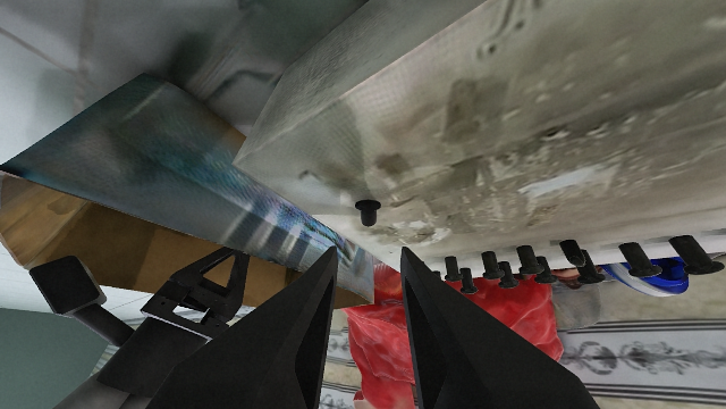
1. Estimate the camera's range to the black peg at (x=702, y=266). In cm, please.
Roughly 12.7 cm.
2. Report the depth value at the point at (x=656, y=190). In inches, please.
Looks like 4.1 in.
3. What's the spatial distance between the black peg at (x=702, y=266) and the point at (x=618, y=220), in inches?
approx 2.2 in
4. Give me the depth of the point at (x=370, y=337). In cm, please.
It's roughly 50.5 cm from the lens.
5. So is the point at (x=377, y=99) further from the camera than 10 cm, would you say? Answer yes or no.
No
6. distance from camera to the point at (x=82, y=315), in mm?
173 mm.
